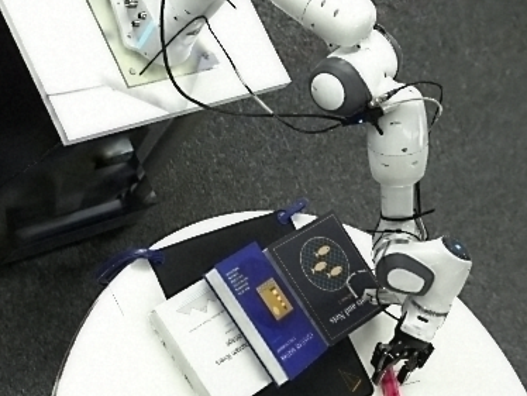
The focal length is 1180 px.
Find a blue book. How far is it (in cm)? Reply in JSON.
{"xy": [281, 319], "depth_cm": 230.5}
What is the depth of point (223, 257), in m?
2.38
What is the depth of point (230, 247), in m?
2.40
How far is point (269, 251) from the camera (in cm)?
237.6
